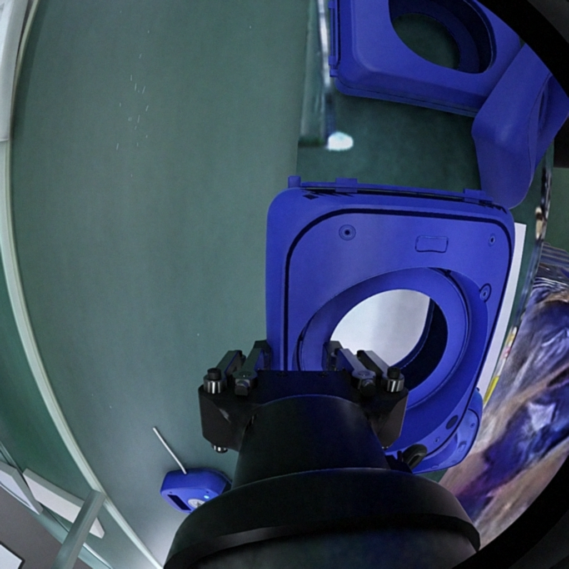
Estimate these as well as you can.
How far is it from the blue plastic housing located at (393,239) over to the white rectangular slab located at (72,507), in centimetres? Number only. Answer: 135.5
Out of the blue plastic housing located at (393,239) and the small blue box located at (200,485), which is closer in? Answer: blue plastic housing
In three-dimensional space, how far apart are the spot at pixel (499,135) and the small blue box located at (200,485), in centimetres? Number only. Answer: 72.3
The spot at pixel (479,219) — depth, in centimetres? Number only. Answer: 13.4
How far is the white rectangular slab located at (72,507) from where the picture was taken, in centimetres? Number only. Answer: 68.6
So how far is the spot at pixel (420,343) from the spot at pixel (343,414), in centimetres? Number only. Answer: 21.3
